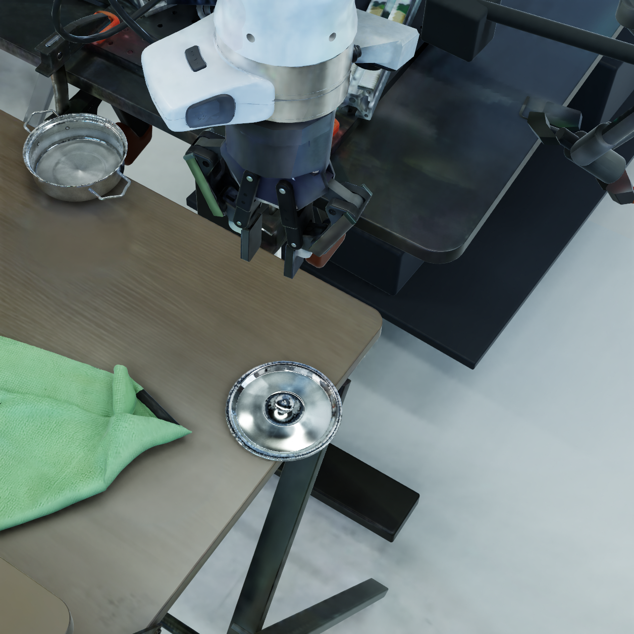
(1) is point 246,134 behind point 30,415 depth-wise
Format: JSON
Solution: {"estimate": false}
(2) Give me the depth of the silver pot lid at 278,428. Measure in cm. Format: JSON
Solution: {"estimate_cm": 92.7}
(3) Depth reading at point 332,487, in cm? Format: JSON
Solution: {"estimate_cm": 162.8}
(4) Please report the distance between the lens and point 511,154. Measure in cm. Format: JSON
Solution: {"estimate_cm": 107.2}
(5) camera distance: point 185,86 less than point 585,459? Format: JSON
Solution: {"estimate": true}
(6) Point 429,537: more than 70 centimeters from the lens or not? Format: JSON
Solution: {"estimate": true}
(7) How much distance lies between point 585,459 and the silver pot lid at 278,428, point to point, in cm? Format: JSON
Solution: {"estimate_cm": 94.7}
